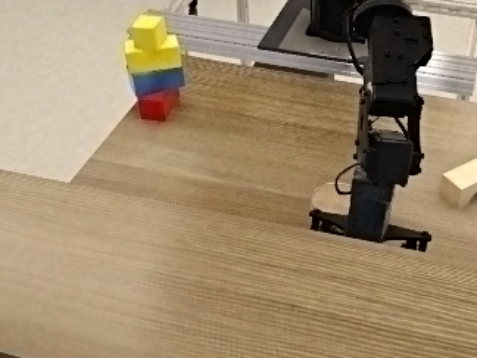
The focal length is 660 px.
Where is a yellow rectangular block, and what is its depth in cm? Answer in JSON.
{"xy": [152, 61], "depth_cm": 76.5}
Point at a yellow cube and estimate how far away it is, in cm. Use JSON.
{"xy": [155, 28], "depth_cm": 73.7}
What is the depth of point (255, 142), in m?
0.774
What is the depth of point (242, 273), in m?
0.454
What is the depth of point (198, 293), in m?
0.440
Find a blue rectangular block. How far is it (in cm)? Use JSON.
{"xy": [147, 87], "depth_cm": 78.2}
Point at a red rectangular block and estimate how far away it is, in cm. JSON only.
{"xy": [158, 108], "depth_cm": 78.7}
